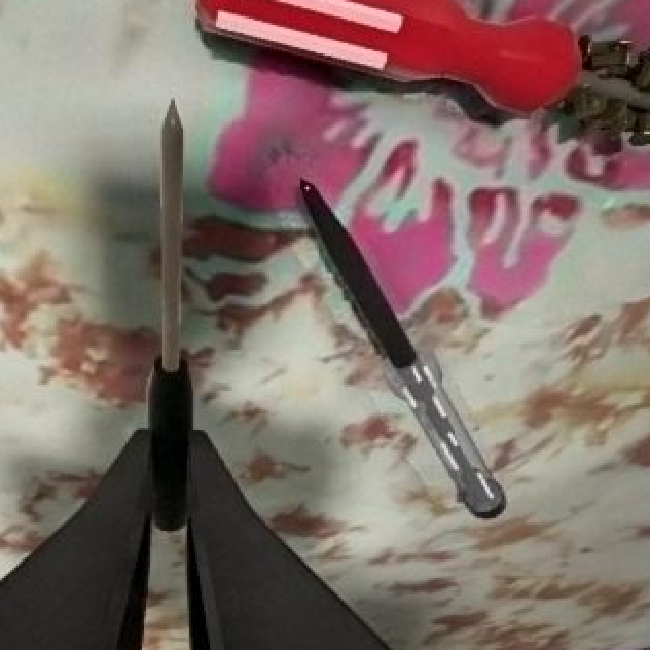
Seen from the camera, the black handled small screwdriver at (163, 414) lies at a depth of 9.9 cm.
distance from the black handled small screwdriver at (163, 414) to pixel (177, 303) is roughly 2.3 cm
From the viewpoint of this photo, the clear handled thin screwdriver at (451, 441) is 16.7 cm away.
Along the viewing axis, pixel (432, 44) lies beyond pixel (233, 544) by 3.1 cm.
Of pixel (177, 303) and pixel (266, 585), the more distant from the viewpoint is pixel (177, 303).
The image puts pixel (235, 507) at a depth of 7.8 cm.
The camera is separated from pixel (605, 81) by 11.5 cm.
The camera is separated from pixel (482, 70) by 10.6 cm.
